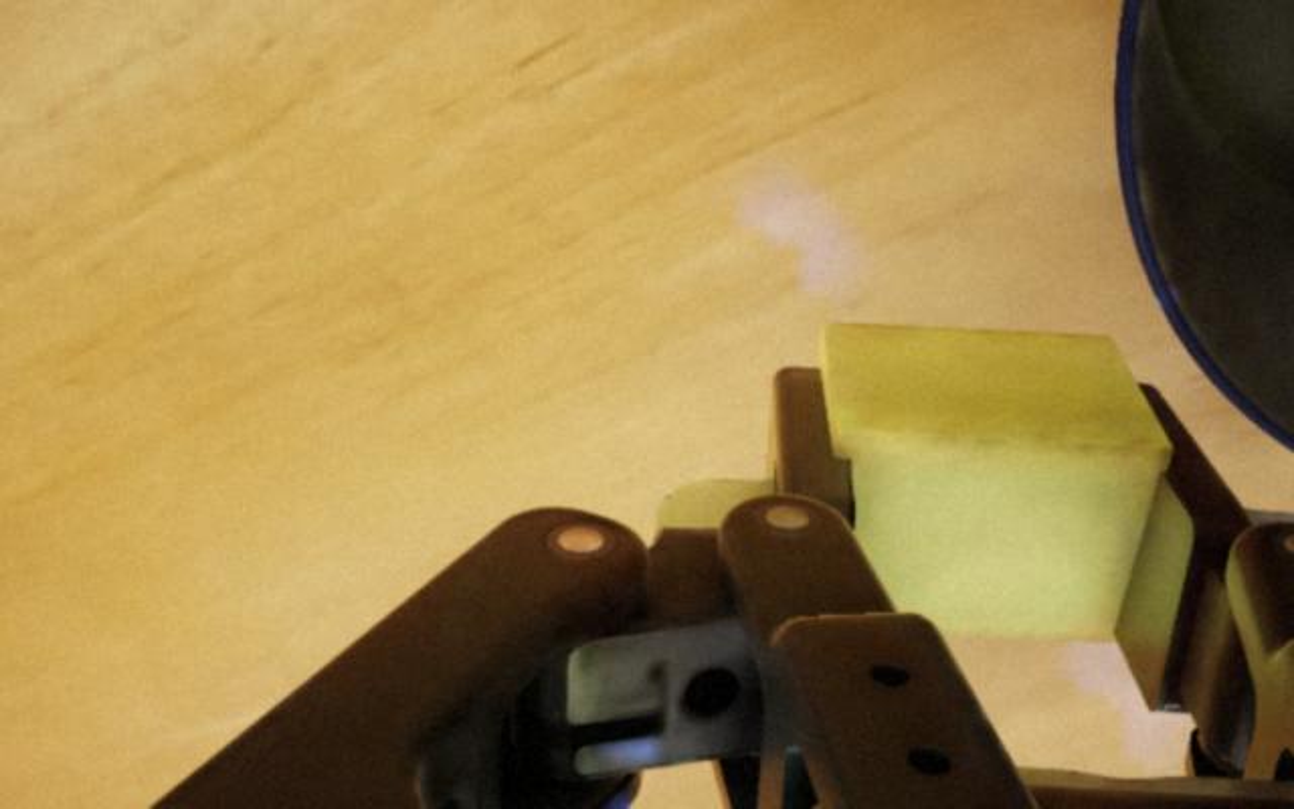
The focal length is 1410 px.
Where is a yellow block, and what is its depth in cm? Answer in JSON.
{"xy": [1038, 476], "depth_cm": 14.3}
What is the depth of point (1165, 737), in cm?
34.6
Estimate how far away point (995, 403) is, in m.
0.148
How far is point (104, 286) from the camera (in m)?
0.278
